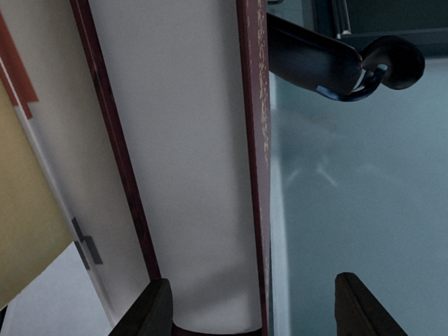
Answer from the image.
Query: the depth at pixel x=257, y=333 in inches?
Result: 5.0 inches
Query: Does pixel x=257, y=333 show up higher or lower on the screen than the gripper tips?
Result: lower
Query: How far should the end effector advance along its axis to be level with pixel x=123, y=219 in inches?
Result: 1.4 inches
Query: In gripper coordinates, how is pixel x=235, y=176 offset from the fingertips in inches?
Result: 0.2 inches to the left; 1.1 inches up; 0.7 inches forward
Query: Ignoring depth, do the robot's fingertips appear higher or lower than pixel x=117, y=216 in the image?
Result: lower
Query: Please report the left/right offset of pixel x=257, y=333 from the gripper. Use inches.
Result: 0.1 inches to the right
